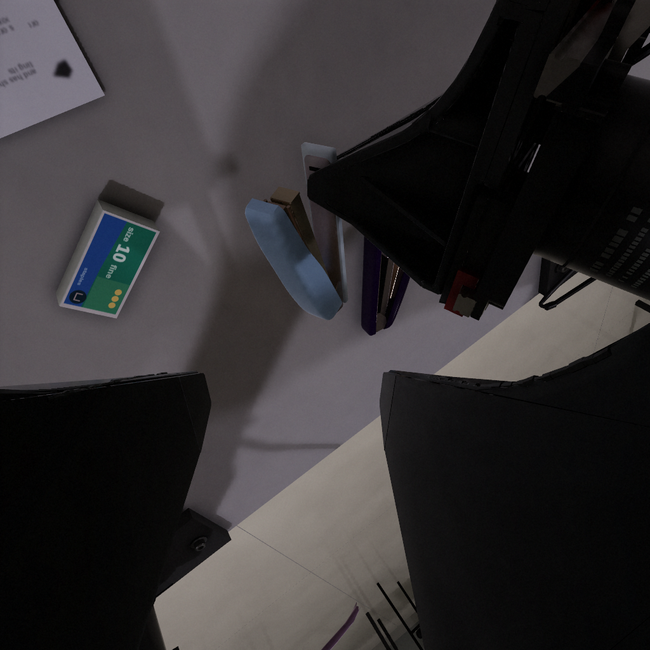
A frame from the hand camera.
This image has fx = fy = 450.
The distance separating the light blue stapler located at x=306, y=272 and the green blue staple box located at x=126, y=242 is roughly 8.7 centimeters.
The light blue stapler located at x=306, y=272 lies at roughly 20.5 centimeters from the camera.
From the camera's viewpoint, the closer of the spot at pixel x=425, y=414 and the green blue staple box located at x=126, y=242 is the spot at pixel x=425, y=414.
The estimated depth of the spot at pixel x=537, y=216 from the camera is 12.4 centimeters.
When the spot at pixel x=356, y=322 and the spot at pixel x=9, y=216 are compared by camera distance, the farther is the spot at pixel x=356, y=322.
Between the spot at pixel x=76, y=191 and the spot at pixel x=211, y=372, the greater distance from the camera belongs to the spot at pixel x=211, y=372.
